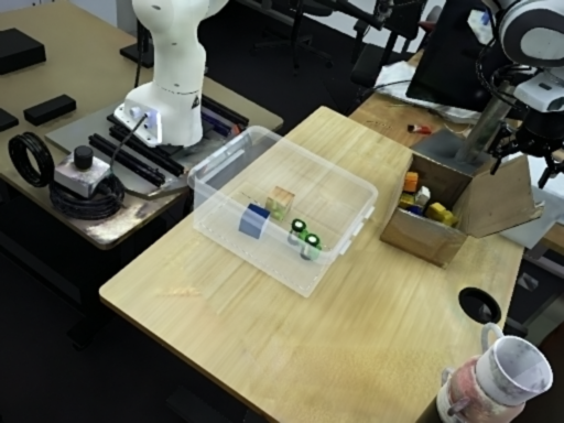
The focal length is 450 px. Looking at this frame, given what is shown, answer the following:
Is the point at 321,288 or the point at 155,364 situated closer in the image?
the point at 321,288

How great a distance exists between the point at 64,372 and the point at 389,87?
1535 mm

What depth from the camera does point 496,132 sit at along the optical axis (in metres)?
0.846

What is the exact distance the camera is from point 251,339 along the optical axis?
0.788 m

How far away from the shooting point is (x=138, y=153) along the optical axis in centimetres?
107.3

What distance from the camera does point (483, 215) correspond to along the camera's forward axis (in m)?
0.958

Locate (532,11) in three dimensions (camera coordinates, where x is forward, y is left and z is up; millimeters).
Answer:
(686, -383, 305)

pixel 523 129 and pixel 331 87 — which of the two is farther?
pixel 331 87

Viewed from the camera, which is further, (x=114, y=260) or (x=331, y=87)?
(x=331, y=87)

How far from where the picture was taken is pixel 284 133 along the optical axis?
8.903 ft

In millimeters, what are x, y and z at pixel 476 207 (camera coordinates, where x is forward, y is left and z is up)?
(996, -431, 9)

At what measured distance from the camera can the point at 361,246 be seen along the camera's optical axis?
1.009 meters

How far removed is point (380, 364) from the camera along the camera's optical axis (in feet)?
2.649

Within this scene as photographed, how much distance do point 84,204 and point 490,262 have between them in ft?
2.985

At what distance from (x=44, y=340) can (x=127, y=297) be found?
0.954 meters

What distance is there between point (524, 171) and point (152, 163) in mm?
836

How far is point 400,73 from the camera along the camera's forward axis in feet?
6.069
